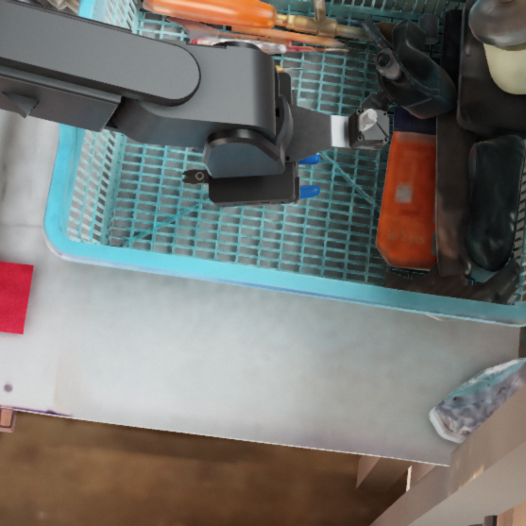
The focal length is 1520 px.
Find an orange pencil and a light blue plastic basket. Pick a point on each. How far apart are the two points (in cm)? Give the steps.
Orange pencil: at (318, 42), depth ~ 134.2 cm
Light blue plastic basket: at (131, 259), depth ~ 118.2 cm
Offset across the image ~ 24.2 cm
Depth offset = 134.2 - 118.2 = 16.0 cm
Straight-line distance = sqrt(offset across the image**2 + depth offset**2) = sqrt(24.2**2 + 16.0**2) = 29.0 cm
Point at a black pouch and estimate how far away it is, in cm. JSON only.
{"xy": [494, 242], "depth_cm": 124.5}
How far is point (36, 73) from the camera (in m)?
1.00
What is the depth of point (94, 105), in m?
1.02
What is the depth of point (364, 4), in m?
1.35
